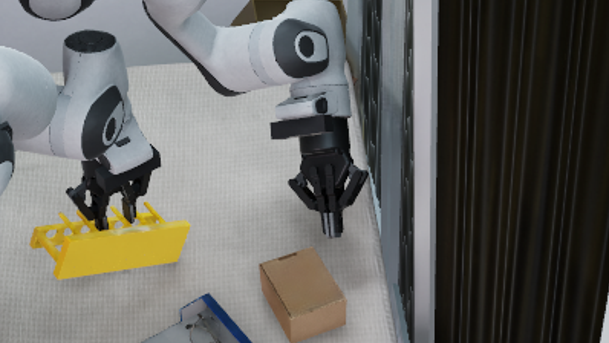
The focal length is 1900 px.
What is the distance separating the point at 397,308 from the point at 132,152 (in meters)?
0.992

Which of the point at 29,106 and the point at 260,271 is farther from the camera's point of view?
the point at 260,271

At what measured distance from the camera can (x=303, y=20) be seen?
274.7 centimetres

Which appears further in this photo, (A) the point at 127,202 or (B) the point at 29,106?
(A) the point at 127,202

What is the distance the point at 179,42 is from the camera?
270.9cm

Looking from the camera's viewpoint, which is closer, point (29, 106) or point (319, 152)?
point (29, 106)

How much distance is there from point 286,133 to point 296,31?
0.153 m

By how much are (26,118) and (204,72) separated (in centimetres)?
55.0

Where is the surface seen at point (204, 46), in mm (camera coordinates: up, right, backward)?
(180, -144, -2734)

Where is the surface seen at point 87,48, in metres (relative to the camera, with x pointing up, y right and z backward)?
(0.165, -0.290, -2.541)

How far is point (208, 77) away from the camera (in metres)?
2.772

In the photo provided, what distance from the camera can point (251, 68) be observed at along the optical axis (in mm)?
2724

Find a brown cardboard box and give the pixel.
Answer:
(319,308)

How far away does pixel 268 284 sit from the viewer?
277.8 centimetres

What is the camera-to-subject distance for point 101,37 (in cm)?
257.7

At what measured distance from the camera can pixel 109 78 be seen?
2554 mm

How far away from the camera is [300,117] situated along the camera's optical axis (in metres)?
2.743

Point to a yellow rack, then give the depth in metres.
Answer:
[115,245], 2.757 metres

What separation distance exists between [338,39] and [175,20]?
11.24 inches
